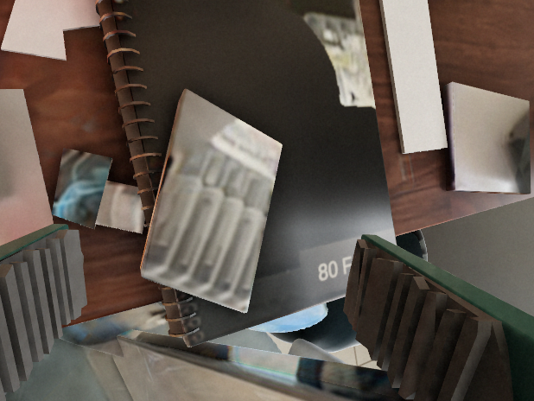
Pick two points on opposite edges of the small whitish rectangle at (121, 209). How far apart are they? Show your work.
Real span ≈ 2.4 cm
Opposite edges: (118, 228), (127, 185)
Span in the image = √((127 − 118)² + (228 − 185)²) = 44 px
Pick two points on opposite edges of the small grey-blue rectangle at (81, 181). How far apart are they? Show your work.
Real span ≈ 3.6 cm
Opposite edges: (73, 221), (88, 153)
Span in the image = √((88 − 73)² + (221 − 153)²) = 70 px
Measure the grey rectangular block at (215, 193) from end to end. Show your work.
Real span ≈ 9.2 cm
Opposite edges: (192, 294), (233, 115)
Span in the image = √((233 − 192)² + (294 − 115)²) = 184 px
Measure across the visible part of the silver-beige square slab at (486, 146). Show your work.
Real span ≈ 9.2 cm
Opposite edges: (486, 90), (486, 192)
Span in the image = 192 − 90 = 102 px
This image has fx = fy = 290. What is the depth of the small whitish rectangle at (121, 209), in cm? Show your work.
Distance from the camera = focal length × real span / span in the image = 290 × 2.4 / 44 = 15.8 cm
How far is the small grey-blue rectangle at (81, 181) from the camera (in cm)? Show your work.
Distance from the camera = focal length × real span / span in the image = 290 × 3.6 / 70 = 14.9 cm
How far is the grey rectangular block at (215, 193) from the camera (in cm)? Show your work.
Distance from the camera = focal length × real span / span in the image = 290 × 9.2 / 184 = 14.5 cm
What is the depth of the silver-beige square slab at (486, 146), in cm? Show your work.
Distance from the camera = focal length × real span / span in the image = 290 × 9.2 / 102 = 26.2 cm
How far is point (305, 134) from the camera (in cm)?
18.3
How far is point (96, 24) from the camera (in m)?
0.156
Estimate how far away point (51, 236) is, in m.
0.069
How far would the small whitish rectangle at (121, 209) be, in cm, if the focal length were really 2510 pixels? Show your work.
Distance from the camera = focal length × real span / span in the image = 2510 × 2.4 / 44 = 136.9 cm
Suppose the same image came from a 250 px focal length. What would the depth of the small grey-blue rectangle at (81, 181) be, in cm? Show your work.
Distance from the camera = focal length × real span / span in the image = 250 × 3.6 / 70 = 12.9 cm
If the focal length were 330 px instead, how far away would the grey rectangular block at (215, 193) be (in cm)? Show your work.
Distance from the camera = focal length × real span / span in the image = 330 × 9.2 / 184 = 16.5 cm
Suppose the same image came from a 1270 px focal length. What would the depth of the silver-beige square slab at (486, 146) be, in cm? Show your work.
Distance from the camera = focal length × real span / span in the image = 1270 × 9.2 / 102 = 114.5 cm
